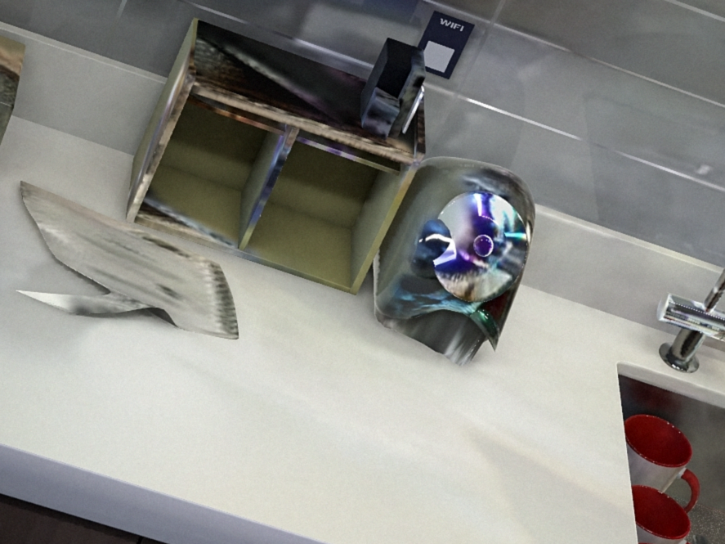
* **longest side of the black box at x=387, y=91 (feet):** 0.4
